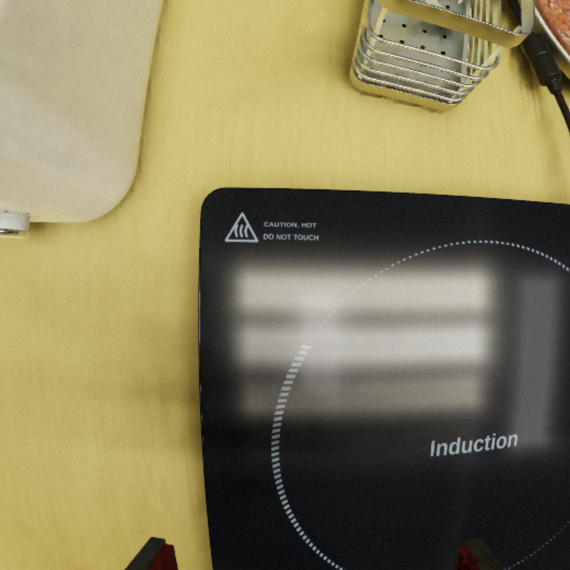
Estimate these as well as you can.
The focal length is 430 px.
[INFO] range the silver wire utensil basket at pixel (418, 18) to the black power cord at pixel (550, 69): 13.0 cm
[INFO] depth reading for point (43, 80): 12.5 cm
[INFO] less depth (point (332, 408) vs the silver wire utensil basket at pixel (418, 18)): the silver wire utensil basket at pixel (418, 18)
